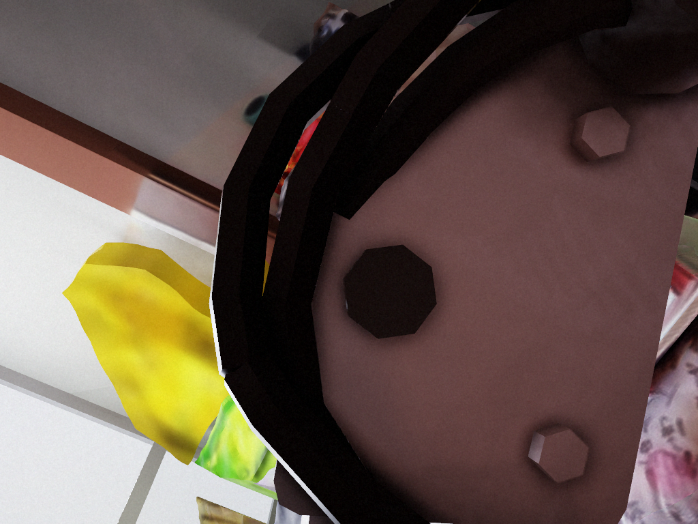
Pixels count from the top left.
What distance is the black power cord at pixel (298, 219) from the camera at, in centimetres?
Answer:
That's 6.2 centimetres.
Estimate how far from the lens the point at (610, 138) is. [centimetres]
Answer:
Its depth is about 6.7 centimetres.
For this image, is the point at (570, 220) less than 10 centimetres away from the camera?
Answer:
Yes.
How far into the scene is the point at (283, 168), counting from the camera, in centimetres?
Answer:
Roughly 6.8 centimetres.
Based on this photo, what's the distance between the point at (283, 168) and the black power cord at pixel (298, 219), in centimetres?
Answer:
Straight line: 0.9 centimetres.
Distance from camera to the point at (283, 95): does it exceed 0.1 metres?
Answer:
No.
